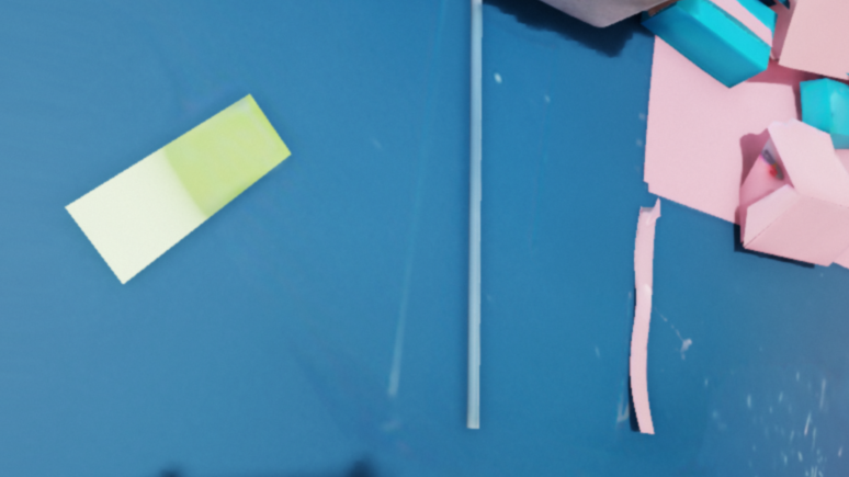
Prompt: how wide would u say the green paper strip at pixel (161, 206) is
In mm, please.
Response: Roughly 40 mm.

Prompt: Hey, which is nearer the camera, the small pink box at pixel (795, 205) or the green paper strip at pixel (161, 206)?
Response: The green paper strip.

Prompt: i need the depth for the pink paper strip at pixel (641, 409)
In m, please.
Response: Roughly 0.449 m.

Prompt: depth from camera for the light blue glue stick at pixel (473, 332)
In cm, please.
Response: Roughly 39.4 cm.

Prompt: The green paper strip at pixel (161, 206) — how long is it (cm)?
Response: Roughly 10.6 cm.

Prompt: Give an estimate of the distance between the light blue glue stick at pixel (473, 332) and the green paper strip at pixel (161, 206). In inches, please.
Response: Roughly 7.4 in.

